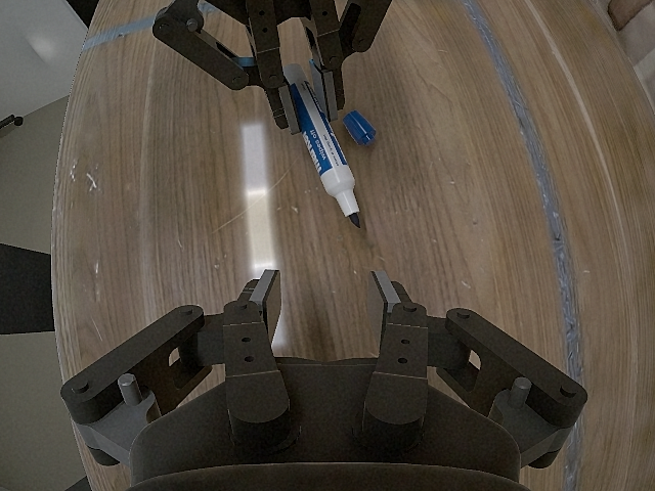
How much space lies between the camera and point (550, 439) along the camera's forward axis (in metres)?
0.06

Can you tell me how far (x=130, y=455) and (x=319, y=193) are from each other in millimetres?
224

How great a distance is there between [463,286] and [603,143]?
24.5 centimetres

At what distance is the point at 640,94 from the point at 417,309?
0.49 metres

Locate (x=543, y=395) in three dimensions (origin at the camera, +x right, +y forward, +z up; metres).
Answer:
(0.054, 0.067, -0.037)

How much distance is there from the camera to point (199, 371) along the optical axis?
0.11m

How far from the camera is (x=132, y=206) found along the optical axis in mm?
254

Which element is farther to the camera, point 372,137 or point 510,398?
point 372,137

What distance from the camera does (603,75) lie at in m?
0.29

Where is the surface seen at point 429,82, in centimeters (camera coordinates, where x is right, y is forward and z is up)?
(9.3, 27.6, 14.9)

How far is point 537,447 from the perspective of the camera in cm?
6.0

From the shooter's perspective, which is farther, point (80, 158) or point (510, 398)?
point (80, 158)

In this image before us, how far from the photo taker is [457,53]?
283mm

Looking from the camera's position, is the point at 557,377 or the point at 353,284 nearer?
the point at 557,377

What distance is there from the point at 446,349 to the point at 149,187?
256 mm

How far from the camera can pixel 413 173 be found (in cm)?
26.1

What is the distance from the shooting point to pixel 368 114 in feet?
0.88
